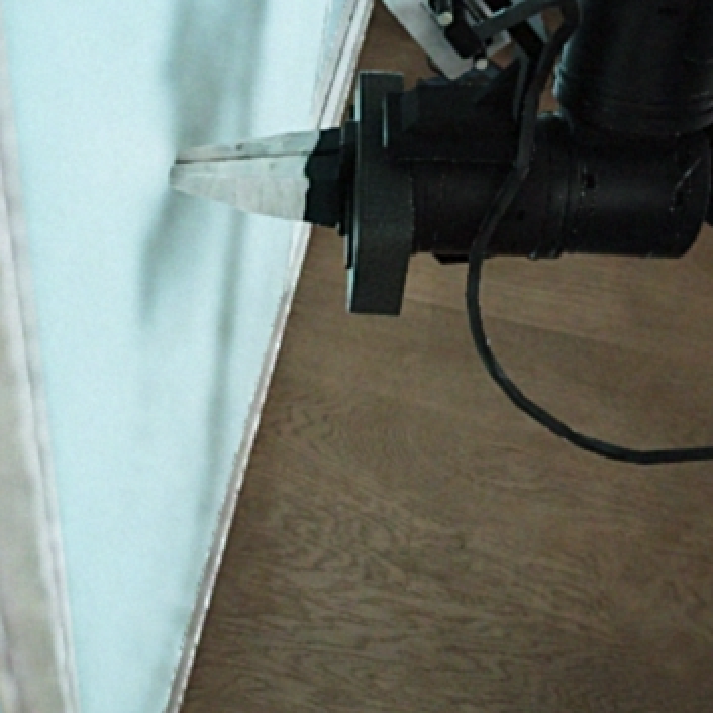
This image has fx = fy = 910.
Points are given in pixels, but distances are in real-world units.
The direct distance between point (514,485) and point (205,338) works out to 739 millimetres.
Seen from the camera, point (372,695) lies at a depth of 1012 millimetres.
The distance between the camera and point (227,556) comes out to 1083 millimetres.
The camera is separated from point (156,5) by 281 millimetres.
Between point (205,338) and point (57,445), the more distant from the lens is point (205,338).
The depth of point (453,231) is 354 millimetres.
